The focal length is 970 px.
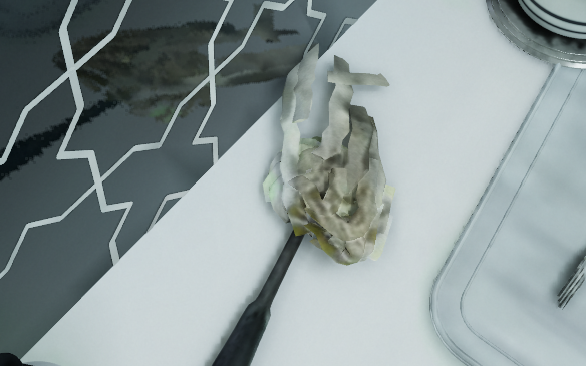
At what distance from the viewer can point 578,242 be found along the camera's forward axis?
691 mm

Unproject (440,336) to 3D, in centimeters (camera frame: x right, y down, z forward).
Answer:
(9.8, 10.3, 64.7)

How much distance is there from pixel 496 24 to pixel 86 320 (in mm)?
406

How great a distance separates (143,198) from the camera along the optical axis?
0.646 metres

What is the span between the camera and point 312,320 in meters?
0.652

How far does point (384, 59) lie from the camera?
30.51 inches

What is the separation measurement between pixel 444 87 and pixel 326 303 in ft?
0.692

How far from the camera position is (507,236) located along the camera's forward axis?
69.0 cm

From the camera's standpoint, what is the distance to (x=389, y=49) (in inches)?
30.73

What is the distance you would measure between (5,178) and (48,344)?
17.8 centimetres

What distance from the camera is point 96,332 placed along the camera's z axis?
0.640m

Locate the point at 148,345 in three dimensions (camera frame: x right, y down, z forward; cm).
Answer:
(-9.6, 10.8, 63.7)

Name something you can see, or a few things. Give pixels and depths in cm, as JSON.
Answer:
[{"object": "plant saucer", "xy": [582, 50], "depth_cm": 77.2}, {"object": "dish mop", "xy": [311, 177], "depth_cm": 67.4}]

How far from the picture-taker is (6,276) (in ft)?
1.807

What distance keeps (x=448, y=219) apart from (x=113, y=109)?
10.68 inches
